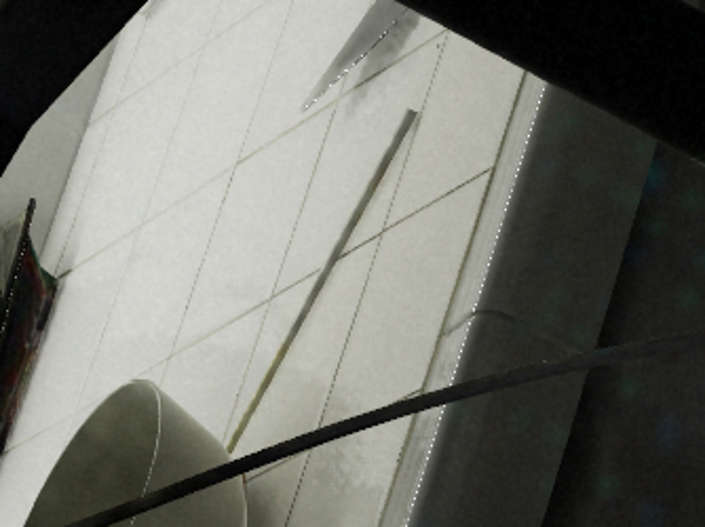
[request] I'd like the distance from the camera to pixel (501,36). Measure in m. Leave out the unit.
[reply] 1.42
[request] I need to know if the thin stick near (296,323) is closer than 1.1 meters to the camera. True or false?
[reply] false
[request] Relative to the camera, is pixel (292,496) farther off than pixel (579,79)? True or false?
[reply] true
[request] Checking: how far is pixel (66,211) from my camera right now? Measure in m. Leave out the unit.
[reply] 2.79
